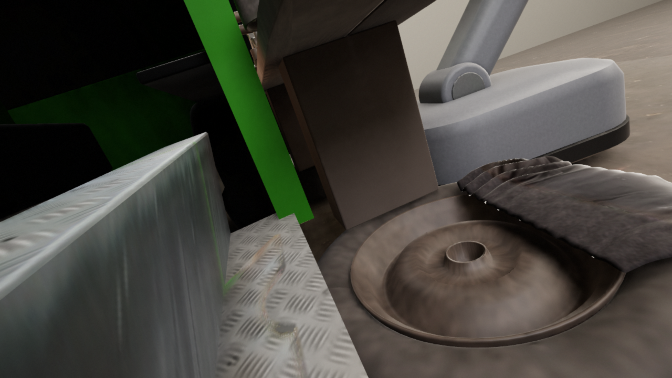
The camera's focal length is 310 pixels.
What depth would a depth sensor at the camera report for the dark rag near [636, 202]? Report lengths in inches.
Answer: 15.1
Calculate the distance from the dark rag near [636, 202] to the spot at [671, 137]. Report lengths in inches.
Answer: 28.6
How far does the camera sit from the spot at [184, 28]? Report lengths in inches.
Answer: 78.7
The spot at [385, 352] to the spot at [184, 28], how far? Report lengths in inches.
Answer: 91.0
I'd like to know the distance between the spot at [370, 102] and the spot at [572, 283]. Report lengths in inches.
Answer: 16.2
